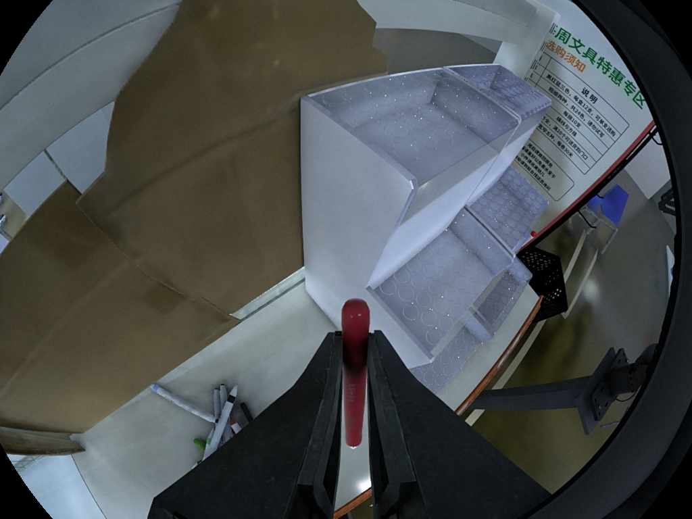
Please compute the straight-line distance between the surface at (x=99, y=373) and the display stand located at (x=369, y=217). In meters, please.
0.315 m
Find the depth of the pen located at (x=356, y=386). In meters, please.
0.100 m
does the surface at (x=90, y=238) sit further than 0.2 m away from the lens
no
